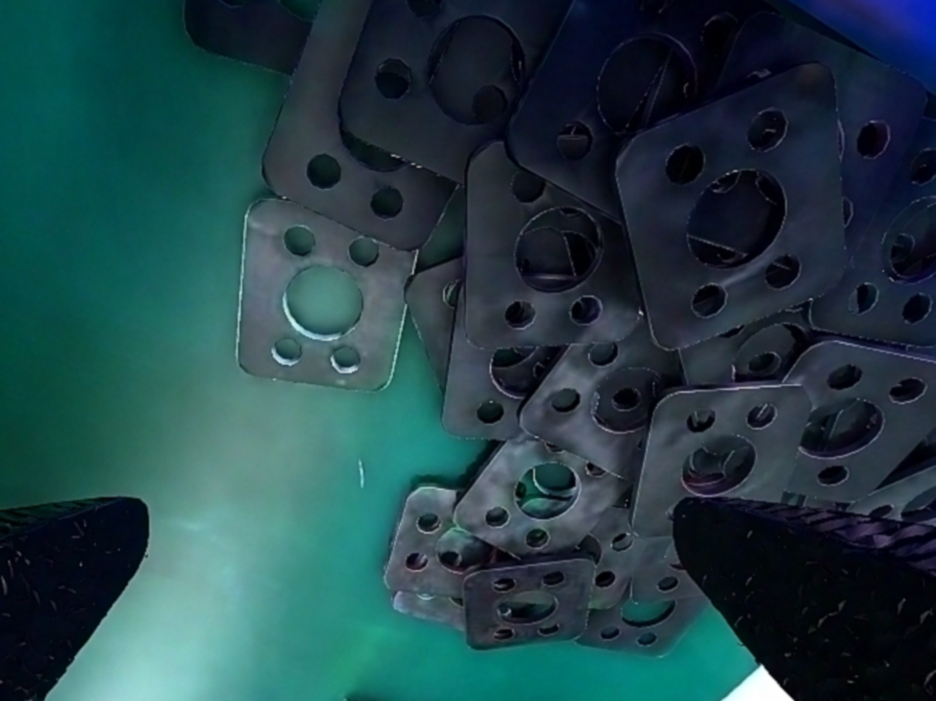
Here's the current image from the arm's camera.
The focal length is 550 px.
Q: What's the approach distance from the fingertips to the dark grey face plate @ (x=465, y=511)? Answer in inches.
A: about 3.1 inches
Q: Please state the horizontal and vertical adjustment that aligns the gripper's axis with the dark grey face plate @ (x=465, y=511). Answer in inches.
A: right 0.9 inches, down 1.5 inches
Q: Need the left-right offset of the dark grey plate @ (x=566, y=601) wrt the fingertips. Answer in inches.
A: right 2.6 inches
Q: Robot, how far up or down in your own frame do you need to shift to line up with the grey face plate @ (x=372, y=279)? Answer in inches.
A: up 1.8 inches
Q: Work out where to send the fingers, relative to themselves, to reach point (x=857, y=275). Answer in inches.
A: right 5.1 inches, up 1.8 inches, forward 1.7 inches
Q: Distance from the jaw tips to the grey face plate @ (x=372, y=279) along the approach axis? Answer in inches.
A: about 2.2 inches
